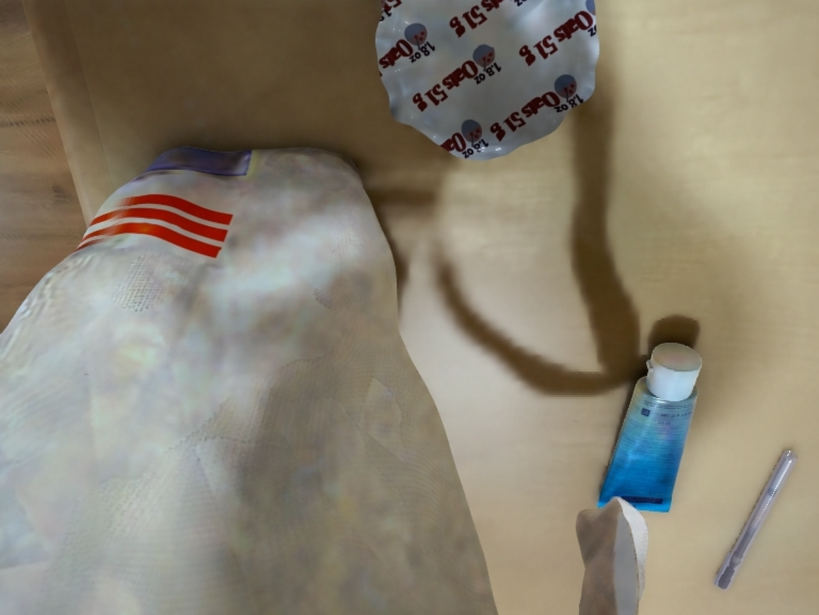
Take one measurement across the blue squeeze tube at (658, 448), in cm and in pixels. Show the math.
Actual size ≈ 4.5 cm
Edges: (618, 438), (682, 454)
Size in pixels = sqrt((682 - 618)^2 + (454 - 438)^2) = 66 px
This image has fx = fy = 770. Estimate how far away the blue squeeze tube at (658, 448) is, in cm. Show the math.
Distance from the camera = focal length * actual size / size in pixels = 770 * 4.5 / 66 = 52.5 cm
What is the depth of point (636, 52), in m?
0.41
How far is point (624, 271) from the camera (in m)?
0.48
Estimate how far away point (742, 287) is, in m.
0.48
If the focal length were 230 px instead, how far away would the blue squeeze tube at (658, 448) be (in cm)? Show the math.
Distance from the camera = focal length * actual size / size in pixels = 230 * 4.5 / 66 = 15.7 cm
